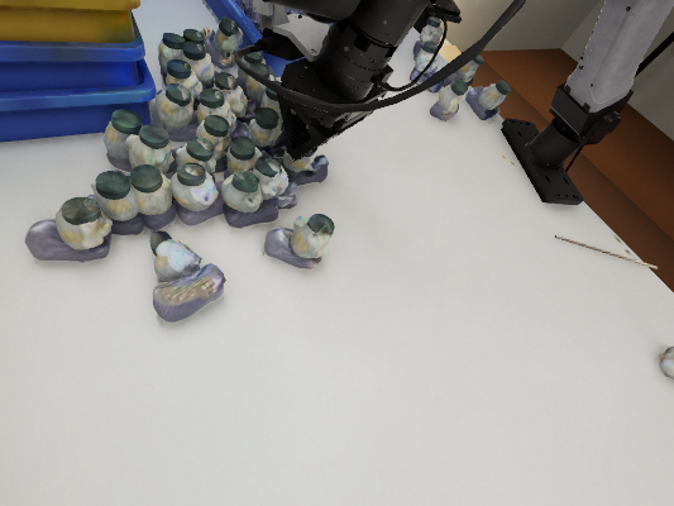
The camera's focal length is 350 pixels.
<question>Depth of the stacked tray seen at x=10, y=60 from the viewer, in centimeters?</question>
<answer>30.1 centimeters</answer>
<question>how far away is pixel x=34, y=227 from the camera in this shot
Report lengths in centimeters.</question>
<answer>29.1 centimeters</answer>
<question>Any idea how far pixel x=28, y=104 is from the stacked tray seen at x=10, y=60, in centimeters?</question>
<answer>4.5 centimeters</answer>
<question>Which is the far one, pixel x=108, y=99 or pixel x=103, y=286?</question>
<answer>Pixel x=108, y=99</answer>
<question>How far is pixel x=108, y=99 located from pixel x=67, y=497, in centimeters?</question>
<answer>37.5 centimeters</answer>
